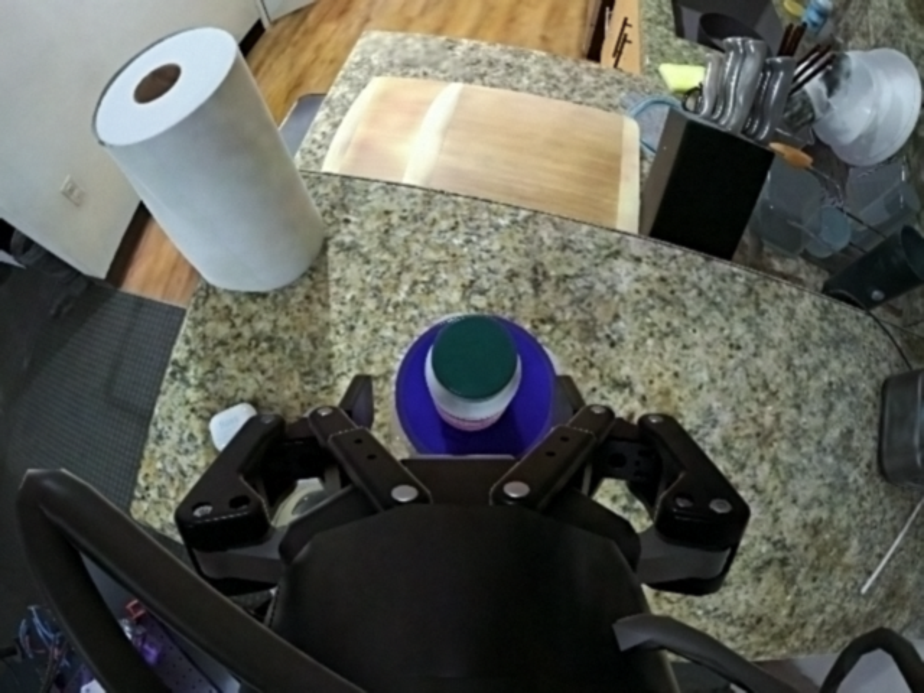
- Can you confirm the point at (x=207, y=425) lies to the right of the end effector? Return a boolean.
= False
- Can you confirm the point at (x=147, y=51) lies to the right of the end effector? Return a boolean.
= False
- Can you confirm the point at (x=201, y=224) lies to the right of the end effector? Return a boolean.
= False
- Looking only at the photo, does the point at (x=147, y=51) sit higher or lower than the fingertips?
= Higher
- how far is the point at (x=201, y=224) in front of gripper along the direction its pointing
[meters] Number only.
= 0.198
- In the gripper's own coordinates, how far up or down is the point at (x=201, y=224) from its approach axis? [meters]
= up: 0.065
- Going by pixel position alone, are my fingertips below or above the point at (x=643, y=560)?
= Above
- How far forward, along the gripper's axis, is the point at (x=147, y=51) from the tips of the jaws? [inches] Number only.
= 6.6
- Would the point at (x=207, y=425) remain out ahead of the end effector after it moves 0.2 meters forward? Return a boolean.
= True
